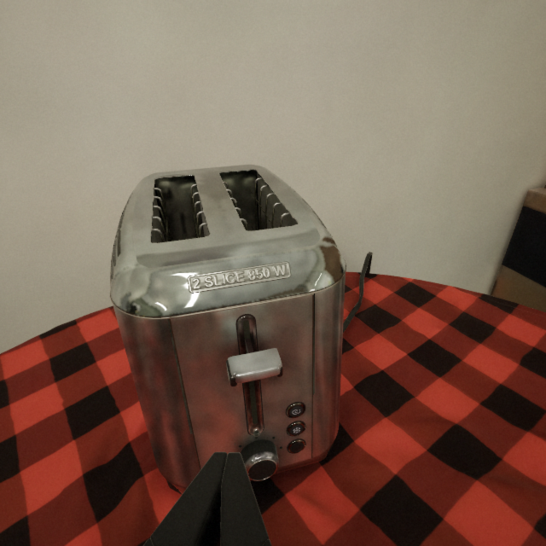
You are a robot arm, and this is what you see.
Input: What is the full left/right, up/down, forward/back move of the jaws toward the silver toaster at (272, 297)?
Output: right: 1.4 centimetres / up: 2.2 centimetres / forward: 9.7 centimetres
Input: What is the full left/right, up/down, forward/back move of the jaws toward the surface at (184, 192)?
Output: left: 7.0 centimetres / up: 7.0 centimetres / forward: 25.7 centimetres
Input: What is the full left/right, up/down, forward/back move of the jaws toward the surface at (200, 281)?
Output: left: 2.4 centimetres / up: 3.4 centimetres / forward: 8.9 centimetres
